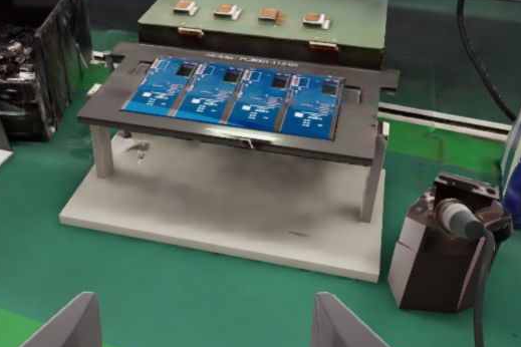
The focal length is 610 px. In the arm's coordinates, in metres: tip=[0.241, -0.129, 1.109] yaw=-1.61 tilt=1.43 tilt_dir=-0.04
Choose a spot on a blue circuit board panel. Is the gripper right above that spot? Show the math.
Blue circuit board panel: pixel (308, 108)
Spot straight below the gripper: below the image
Offset right in the image ≈ 0.084 m
Offset up in the image ≈ 0.383 m
Image right, in the arm's axes = (cos(yaw), sin(yaw)) = (cos(-1.61), sin(-1.61)) = (-0.039, -0.999)
Image up, in the arm's axes = (-sin(yaw), cos(yaw)) = (0.999, -0.039)
Move = offset right · image right + offset up · image up = 0.084 · (-0.039, -0.999) + 0.383 · (0.999, -0.039) = (0.379, -0.099) m
New position = tip + move = (0.241, -0.129) + (0.379, -0.099) = (0.620, -0.228) m
Length of the move = √(0.379² + (-0.099)²) = 0.392 m
Lined up (within 0.02 m)? 0.392 ≥ 0.02, so no
